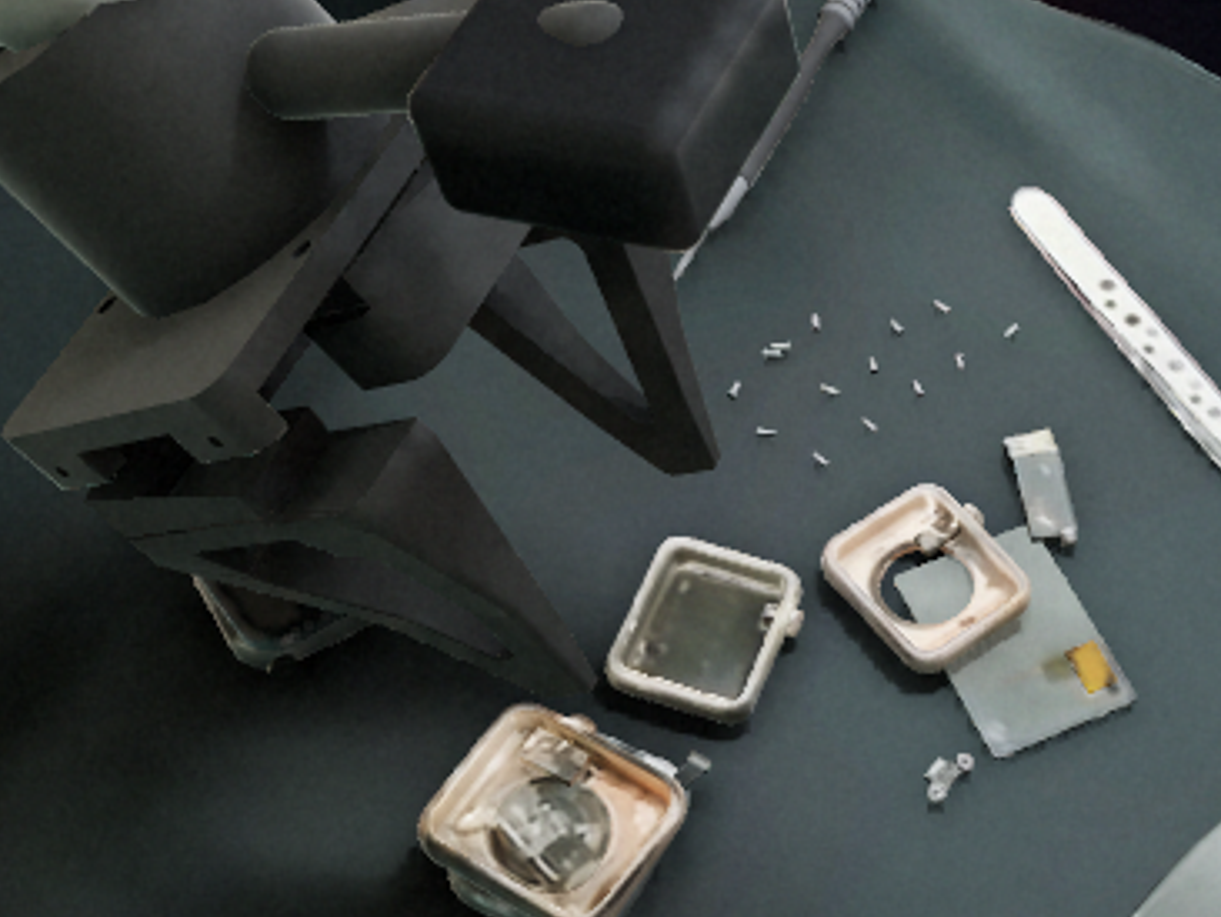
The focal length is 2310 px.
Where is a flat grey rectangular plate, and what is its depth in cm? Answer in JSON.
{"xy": [1005, 698], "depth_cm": 49.1}
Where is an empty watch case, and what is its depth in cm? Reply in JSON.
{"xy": [678, 618], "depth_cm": 49.6}
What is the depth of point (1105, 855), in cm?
47.5
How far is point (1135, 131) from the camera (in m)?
0.587
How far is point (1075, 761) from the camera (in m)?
0.486
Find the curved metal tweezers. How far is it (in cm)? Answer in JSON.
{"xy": [1189, 388], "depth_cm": 53.3}
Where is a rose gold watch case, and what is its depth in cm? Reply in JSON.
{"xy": [518, 818], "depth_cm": 45.8}
